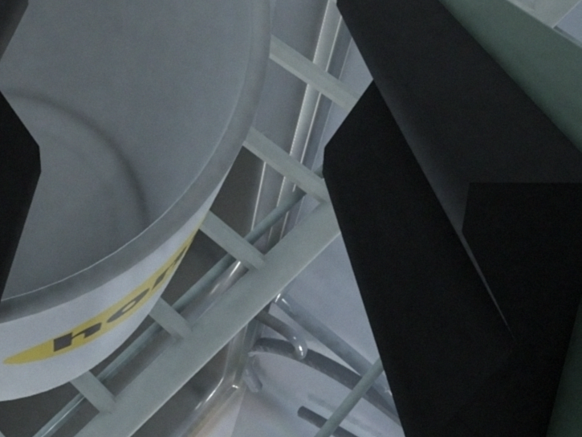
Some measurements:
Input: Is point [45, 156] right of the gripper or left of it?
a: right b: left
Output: b: left
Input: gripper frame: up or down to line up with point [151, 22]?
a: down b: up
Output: a: down
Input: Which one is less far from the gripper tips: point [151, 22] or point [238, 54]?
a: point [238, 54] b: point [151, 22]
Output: a: point [238, 54]
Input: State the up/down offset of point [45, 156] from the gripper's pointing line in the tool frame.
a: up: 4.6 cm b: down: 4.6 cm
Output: b: down: 4.6 cm
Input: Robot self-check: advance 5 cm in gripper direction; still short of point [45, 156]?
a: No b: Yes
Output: b: Yes
